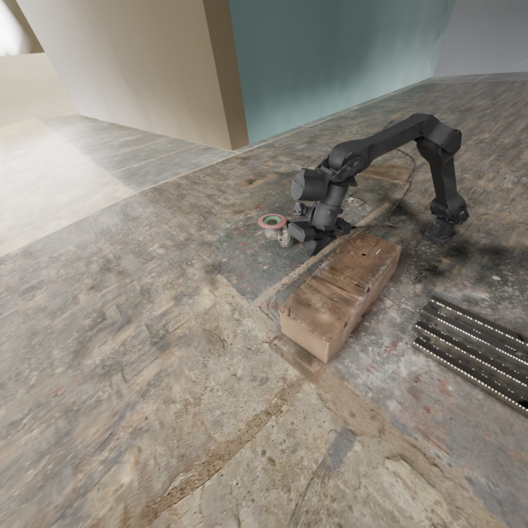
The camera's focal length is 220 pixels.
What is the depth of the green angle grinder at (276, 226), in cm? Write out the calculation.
Real size ≈ 14.1 cm
Edges: (265, 215), (292, 242)
Size in the image = √((292 − 265)² + (242 − 215)²) = 38 px
Depth = focal length × real size ÷ size in the image = 220 × 14.1 ÷ 38 = 81.6 cm
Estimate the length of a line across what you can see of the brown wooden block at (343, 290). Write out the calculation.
Real size ≈ 16.9 cm
Edges: (314, 270), (367, 307)
Size in the image = √((367 − 314)² + (307 − 270)²) = 65 px
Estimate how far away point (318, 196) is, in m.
0.500
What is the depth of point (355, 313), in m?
0.525
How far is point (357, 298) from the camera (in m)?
0.527
